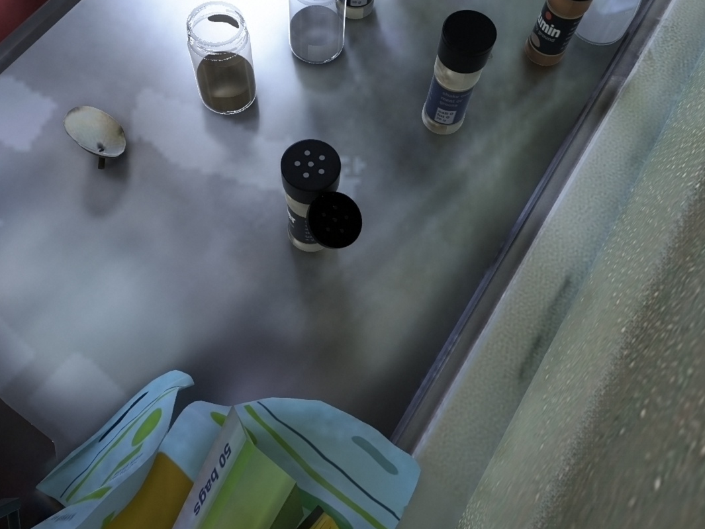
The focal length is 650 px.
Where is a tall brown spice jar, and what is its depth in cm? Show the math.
Pixel: (555, 18)
Opposite edges: (537, 18), (573, 34)
Size in pixels = sqrt((573 - 537)^2 + (34 - 18)^2) = 39 px
Actual size: about 3.5 cm
Depth = focal length * actual size / size in pixels = 650 * 3.5 / 39 = 58.3 cm
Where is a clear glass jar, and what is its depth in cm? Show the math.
Pixel: (325, 22)
Opposite edges: (287, 6), (346, 6)
Size in pixels = 346 - 287 = 59 px
Actual size: about 5.0 cm
Depth = focal length * actual size / size in pixels = 650 * 5.0 / 59 = 55.1 cm
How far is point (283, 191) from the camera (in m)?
0.559
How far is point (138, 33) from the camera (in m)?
0.619
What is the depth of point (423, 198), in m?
0.563
